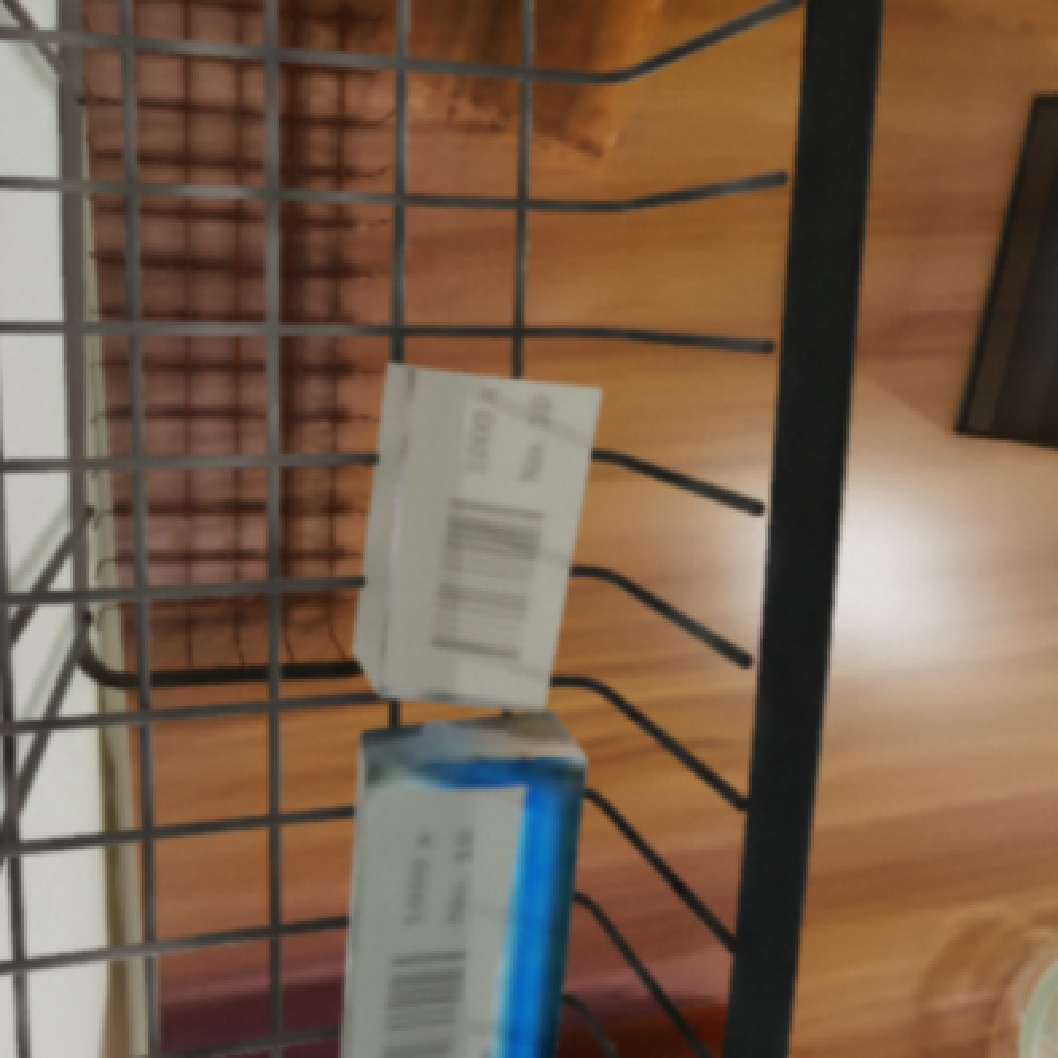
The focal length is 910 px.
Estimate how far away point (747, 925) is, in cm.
12.6
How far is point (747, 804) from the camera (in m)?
0.12
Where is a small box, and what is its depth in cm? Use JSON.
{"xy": [473, 1000], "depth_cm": 15.2}
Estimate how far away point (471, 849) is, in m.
0.15
